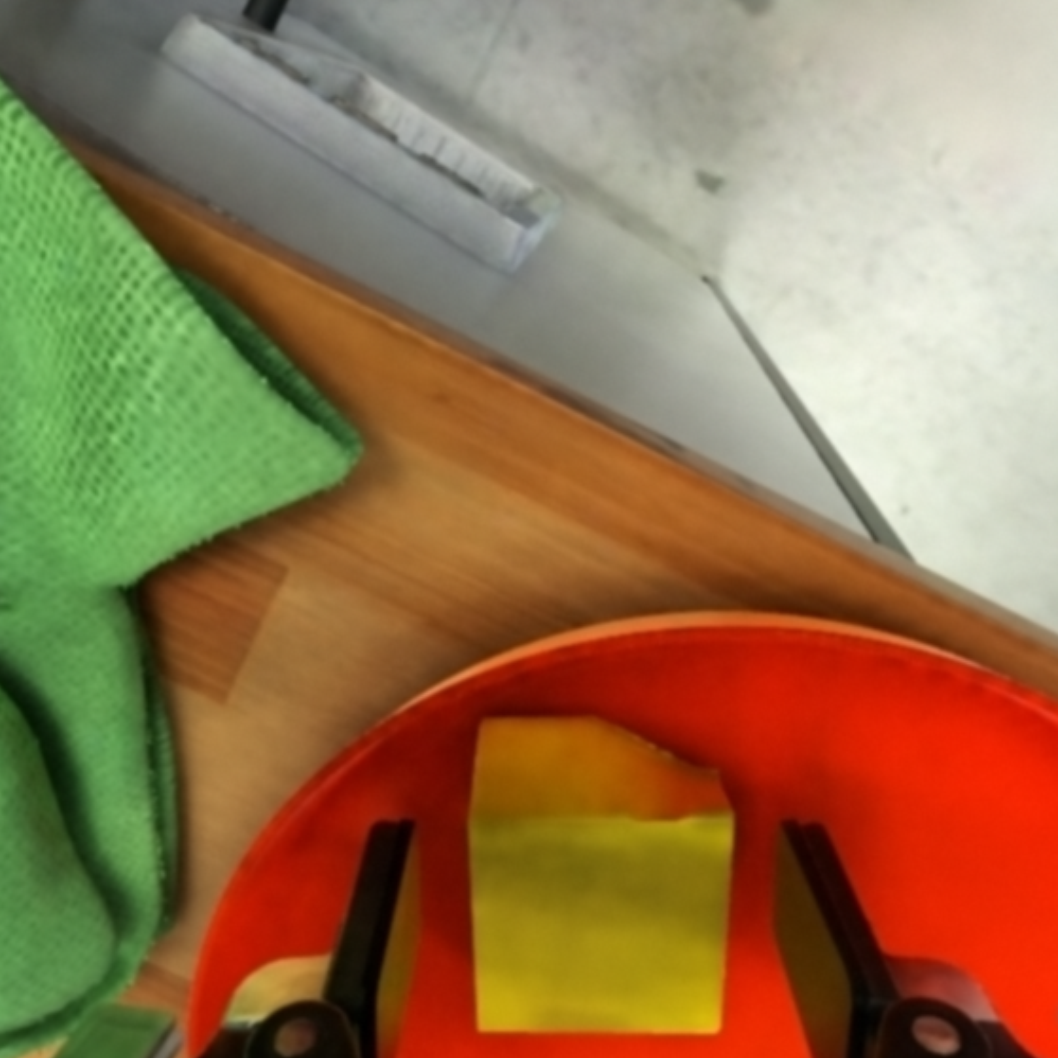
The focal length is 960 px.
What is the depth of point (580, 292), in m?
0.299
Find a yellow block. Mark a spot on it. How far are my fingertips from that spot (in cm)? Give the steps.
Where the fingertips would meet: at (595, 850), depth: about 15.8 cm
Yellow block: at (608, 862), depth: about 14.5 cm
Ahead = object depth - fingertip depth = 14.5 - 15.8 = -1.3 cm
Right of the fingertips: about 0.1 cm
Down from the fingertips: about -0.4 cm
Distance = sqrt(ahead^2 + right^2 + down^2) = sqrt((-1.3)^2 + 0.1^2 + (-0.4)^2) = 1.4 cm
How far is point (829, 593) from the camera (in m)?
0.154
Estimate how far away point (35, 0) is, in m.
0.214
